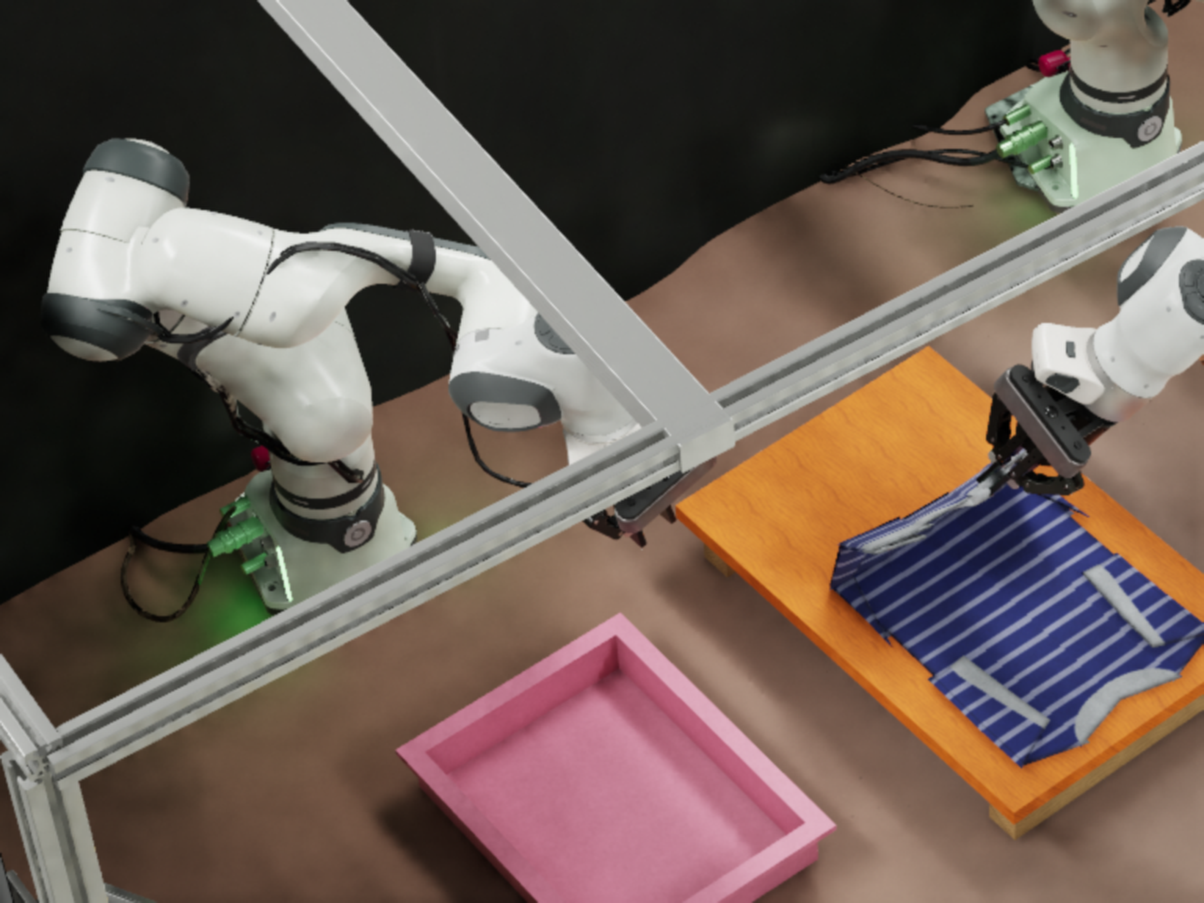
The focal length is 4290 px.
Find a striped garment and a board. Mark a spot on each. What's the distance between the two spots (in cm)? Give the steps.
Striped garment: at (1032, 585), depth ~ 450.9 cm
Board: at (759, 513), depth ~ 460.7 cm
Gap in the image plane ~ 29.3 cm
Depth gap = 460.7 - 450.9 = 9.8 cm
Straight-line distance = sqrt(gap in the image plane**2 + depth gap**2) = sqrt(29.3**2 + 9.8**2) = 30.9 cm
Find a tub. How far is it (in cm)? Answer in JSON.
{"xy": [676, 792], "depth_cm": 445.9}
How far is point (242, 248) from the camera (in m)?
4.07
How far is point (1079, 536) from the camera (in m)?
4.55
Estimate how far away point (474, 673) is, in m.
4.59
